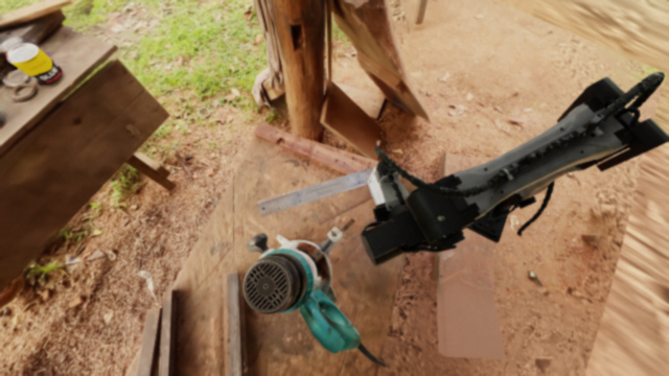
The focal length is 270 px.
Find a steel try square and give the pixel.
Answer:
(345, 182)

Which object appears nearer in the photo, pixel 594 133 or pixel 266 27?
pixel 594 133

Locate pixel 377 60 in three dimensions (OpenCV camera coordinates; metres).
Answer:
(0.194, -0.573, 1.222)

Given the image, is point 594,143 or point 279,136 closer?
point 594,143

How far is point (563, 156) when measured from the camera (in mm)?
312

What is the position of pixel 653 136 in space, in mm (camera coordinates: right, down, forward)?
(329, -53, 282)

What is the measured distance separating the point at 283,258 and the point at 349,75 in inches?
64.46

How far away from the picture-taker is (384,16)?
96.9cm

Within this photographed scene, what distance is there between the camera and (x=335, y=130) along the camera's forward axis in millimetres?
1389

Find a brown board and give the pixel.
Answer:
[363,136]

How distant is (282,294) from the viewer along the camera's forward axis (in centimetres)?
44.4

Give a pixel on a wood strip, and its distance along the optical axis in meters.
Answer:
[166, 371], 0.556 meters

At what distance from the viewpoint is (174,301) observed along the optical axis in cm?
61.6

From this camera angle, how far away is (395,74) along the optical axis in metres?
1.22

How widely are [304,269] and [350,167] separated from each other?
33.5 cm

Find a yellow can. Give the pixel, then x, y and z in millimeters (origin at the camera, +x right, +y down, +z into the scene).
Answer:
[26,61], at (-948, -391, 840)

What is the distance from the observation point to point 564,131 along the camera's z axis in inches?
12.43

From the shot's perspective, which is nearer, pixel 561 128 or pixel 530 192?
pixel 561 128

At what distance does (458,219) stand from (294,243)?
40.4cm

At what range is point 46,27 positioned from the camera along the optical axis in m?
0.93

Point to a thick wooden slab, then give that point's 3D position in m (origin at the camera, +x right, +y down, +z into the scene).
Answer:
(353, 16), at (0.065, -0.578, 0.917)

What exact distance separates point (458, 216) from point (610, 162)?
204mm
